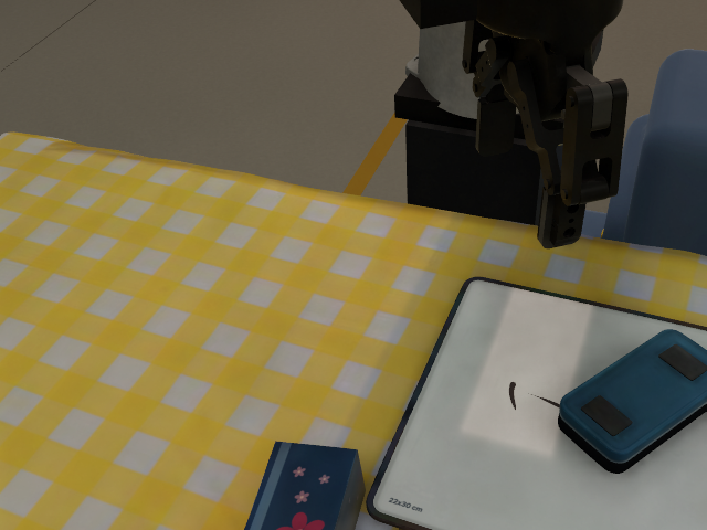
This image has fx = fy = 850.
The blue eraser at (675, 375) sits twenty-two inches from the camera.
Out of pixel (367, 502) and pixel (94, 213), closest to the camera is pixel (367, 502).
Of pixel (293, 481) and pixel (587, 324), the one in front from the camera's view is pixel (293, 481).
